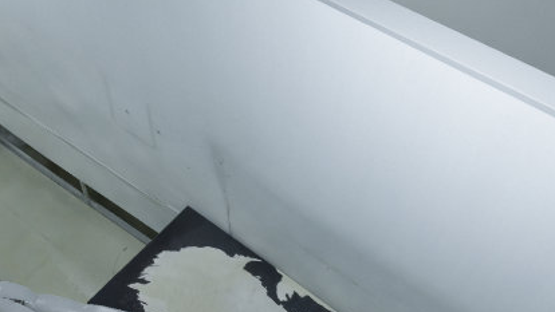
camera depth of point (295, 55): 1.73 meters
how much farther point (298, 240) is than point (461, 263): 0.51 meters
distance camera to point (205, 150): 2.41 meters
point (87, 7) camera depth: 2.26 meters
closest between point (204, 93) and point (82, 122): point (204, 93)
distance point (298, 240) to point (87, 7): 1.08 meters
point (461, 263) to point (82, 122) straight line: 1.81 meters
